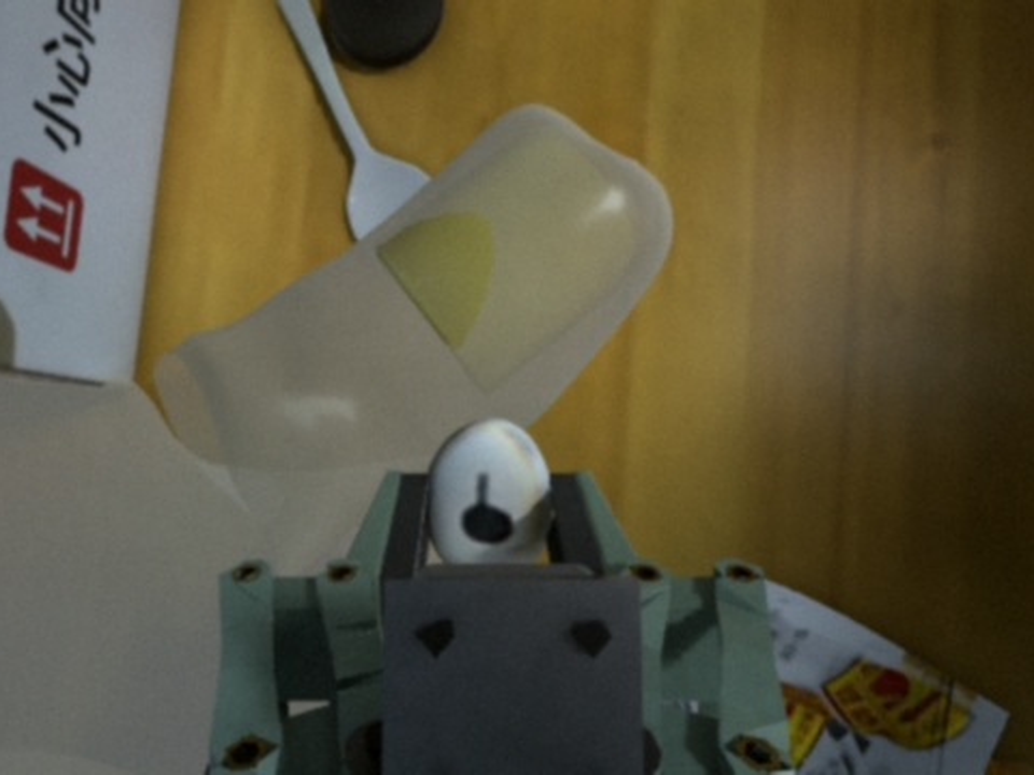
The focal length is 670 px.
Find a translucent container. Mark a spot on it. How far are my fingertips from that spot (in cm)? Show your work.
Where the fingertips would meet: at (487, 506), depth ≈ 19.5 cm
Translucent container: at (352, 336), depth ≈ 24.2 cm
Ahead = object depth - fingertip depth = 24.2 - 19.5 = 4.7 cm
Right of the fingertips ≈ -4.8 cm
Down from the fingertips ≈ -5.3 cm
Distance = sqrt(ahead^2 + right^2 + down^2) = sqrt(4.7^2 + (-4.8)^2 + (-5.3)^2) = 8.6 cm
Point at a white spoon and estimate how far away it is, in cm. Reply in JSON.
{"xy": [380, 186], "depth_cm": 31.6}
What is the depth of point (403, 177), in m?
0.315
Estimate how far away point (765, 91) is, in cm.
31.3
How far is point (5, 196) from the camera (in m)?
0.229
